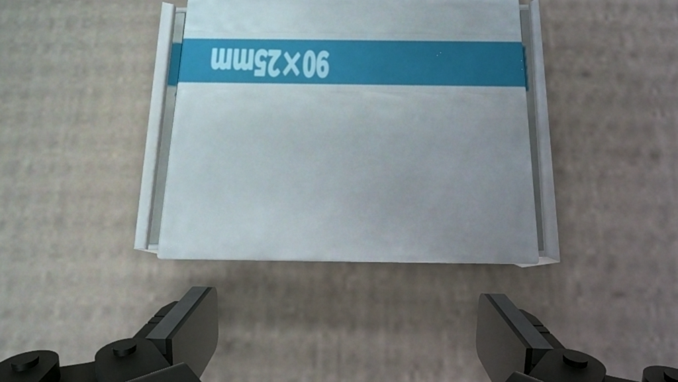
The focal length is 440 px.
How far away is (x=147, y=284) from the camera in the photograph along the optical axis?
0.169m

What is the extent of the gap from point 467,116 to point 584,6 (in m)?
0.099

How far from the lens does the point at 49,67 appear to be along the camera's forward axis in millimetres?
191

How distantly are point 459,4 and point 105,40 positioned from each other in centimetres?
15.1

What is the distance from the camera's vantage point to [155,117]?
149 mm

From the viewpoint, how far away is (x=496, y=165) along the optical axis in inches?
5.66

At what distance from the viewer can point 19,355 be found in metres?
0.093

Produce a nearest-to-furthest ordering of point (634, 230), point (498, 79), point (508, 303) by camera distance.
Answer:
point (508, 303) → point (498, 79) → point (634, 230)

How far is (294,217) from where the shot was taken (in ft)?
0.460

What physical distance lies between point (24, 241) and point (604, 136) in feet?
0.784

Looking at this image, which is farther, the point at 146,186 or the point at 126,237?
the point at 126,237

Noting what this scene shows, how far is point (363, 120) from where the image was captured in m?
0.148

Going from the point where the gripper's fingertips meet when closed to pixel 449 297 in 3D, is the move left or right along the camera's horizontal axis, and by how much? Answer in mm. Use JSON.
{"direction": "right", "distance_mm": 40}

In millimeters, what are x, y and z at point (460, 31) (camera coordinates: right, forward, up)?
(43, 155, 56)

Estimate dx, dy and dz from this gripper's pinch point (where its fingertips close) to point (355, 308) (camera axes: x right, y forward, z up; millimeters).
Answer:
(4, 17, -4)

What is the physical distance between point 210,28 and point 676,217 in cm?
19.3

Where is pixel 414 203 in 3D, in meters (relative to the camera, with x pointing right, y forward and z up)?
(0.024, 0.141, -0.004)

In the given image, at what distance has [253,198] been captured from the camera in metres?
0.142

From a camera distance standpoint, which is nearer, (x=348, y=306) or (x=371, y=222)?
(x=371, y=222)

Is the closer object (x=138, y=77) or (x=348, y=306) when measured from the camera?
(x=348, y=306)

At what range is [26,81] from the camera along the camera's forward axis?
189mm

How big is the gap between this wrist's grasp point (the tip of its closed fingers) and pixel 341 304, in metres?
0.018

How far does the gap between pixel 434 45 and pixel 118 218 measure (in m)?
0.138

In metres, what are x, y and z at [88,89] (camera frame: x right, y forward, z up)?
(-0.108, 0.188, 0.043)

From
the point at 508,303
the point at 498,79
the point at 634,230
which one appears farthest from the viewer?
the point at 634,230

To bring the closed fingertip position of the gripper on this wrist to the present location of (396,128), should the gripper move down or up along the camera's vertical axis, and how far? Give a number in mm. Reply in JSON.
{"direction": "up", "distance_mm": 61}

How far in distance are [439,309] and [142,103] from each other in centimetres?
14.8
